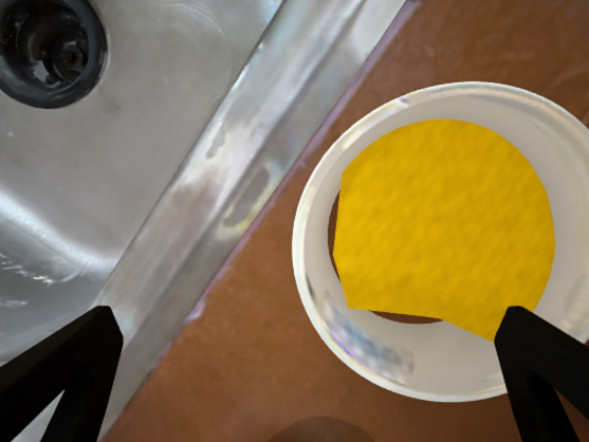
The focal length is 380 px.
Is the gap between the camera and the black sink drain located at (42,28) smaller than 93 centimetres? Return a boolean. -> true
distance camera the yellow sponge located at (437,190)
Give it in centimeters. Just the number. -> 14.7
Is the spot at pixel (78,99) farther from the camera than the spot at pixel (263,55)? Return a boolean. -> true
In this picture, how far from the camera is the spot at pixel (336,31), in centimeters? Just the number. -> 19.1
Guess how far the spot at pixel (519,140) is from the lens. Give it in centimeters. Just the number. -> 14.6
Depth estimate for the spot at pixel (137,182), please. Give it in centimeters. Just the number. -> 36.4
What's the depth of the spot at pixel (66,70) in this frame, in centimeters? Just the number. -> 40.7
